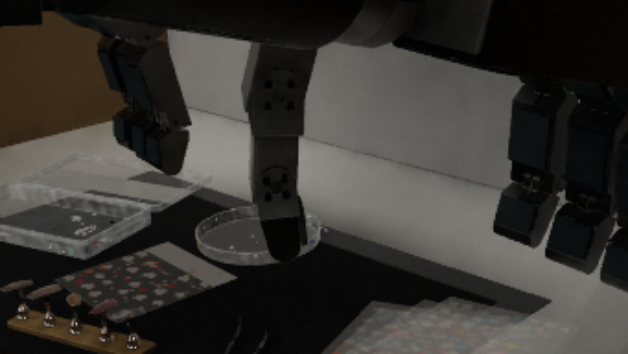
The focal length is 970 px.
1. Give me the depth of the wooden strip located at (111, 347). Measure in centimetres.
About 61.9 cm.
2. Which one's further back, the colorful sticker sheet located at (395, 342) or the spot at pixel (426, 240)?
That would be the spot at pixel (426, 240).
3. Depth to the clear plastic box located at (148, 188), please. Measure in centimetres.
Depth: 88.7 cm.
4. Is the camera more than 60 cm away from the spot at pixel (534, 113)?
No.
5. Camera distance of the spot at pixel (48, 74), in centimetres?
Estimated at 109.2 cm.
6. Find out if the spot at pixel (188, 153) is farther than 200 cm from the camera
No.
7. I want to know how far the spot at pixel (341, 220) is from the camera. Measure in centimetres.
Depth: 82.1 cm.
